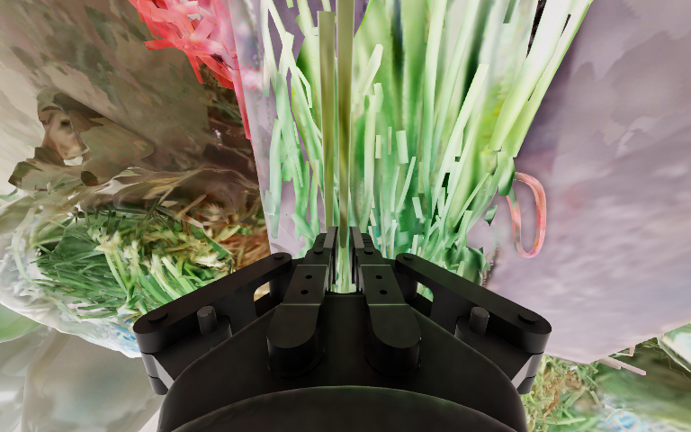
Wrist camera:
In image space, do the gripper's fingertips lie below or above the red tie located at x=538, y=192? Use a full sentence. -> In the shot, the gripper's fingertips are below the red tie located at x=538, y=192.
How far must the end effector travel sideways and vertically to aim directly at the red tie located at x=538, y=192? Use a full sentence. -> For a straight-on approach to the red tie located at x=538, y=192, shift the end effector 14.0 centimeters right and 3.0 centimeters up.
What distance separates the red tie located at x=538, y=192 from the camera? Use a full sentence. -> From the lens, the red tie located at x=538, y=192 is about 16.6 centimeters away.
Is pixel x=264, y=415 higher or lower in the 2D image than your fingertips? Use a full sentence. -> In the 2D image, pixel x=264, y=415 appears lower than the fingertips.
